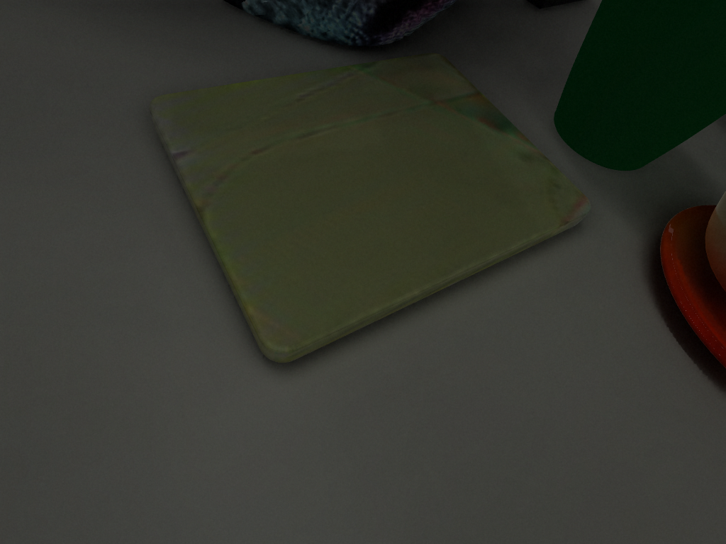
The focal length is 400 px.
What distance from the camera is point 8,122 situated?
0.446 feet

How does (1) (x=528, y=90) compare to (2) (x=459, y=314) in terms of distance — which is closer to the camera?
(2) (x=459, y=314)

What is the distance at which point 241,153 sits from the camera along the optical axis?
135mm

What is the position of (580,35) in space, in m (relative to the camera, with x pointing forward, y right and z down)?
(0.265, 0.146, -0.159)

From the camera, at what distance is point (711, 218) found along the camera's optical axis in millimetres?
152

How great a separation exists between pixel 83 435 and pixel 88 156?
9.3cm

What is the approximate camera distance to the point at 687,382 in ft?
0.43

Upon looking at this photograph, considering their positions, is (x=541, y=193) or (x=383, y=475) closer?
(x=383, y=475)

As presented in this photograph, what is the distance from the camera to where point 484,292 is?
135 millimetres

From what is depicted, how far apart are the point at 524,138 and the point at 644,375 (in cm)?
10.3

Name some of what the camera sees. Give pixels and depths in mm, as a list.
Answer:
- pale yellow flat square [410, 177]: 145 mm

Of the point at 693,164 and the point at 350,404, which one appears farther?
the point at 693,164

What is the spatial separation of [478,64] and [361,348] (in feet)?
0.60

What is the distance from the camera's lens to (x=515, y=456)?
107 millimetres

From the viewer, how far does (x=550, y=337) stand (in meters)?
0.13

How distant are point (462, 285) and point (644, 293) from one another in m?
0.07

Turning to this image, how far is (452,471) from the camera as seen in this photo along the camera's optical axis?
0.335 ft

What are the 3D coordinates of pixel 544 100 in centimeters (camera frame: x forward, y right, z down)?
(21.1, 9.7, -9.1)
